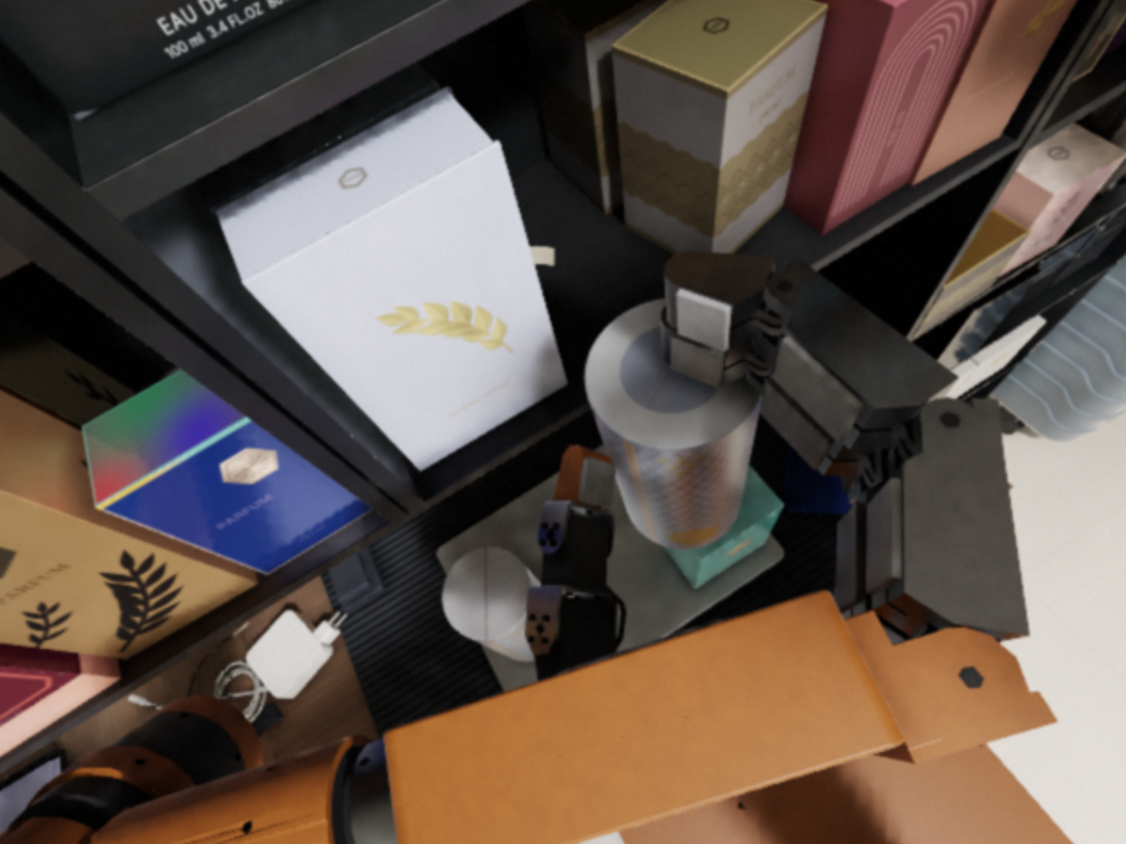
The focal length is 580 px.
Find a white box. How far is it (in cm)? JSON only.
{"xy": [373, 231], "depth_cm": 25.5}
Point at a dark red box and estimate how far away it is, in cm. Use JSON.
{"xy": [13, 731], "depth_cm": 36.9}
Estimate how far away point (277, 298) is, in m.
0.257
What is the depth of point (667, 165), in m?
0.399
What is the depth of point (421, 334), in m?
0.317
